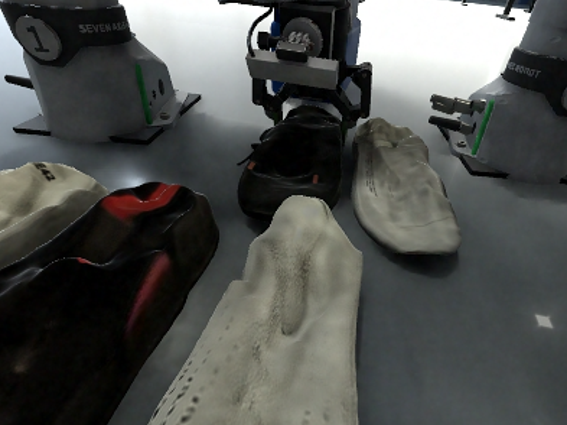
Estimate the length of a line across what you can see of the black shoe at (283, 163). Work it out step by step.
Physical span ~ 13.2 cm
Edge pixels: (236, 163), (341, 163)
Span in the image = 341 - 236 = 105 px
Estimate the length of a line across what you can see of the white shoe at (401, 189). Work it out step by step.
Physical span ~ 9.6 cm
Edge pixels: (352, 209), (438, 175)
Span in the image = sqrt((438 - 352)**2 + (209 - 175)**2) = 92 px
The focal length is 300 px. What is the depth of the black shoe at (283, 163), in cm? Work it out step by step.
Depth = focal length * physical span / span in the image = 300 * 13.2 / 105 = 37.7 cm
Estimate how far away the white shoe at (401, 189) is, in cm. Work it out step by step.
Depth = focal length * physical span / span in the image = 300 * 9.6 / 92 = 31.3 cm
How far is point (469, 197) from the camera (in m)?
0.366
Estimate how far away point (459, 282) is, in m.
0.257
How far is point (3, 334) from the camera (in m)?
0.152
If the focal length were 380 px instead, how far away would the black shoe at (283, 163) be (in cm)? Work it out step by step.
Depth = focal length * physical span / span in the image = 380 * 13.2 / 105 = 47.8 cm
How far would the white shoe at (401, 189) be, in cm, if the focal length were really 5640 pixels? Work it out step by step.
Depth = focal length * physical span / span in the image = 5640 * 9.6 / 92 = 588.5 cm
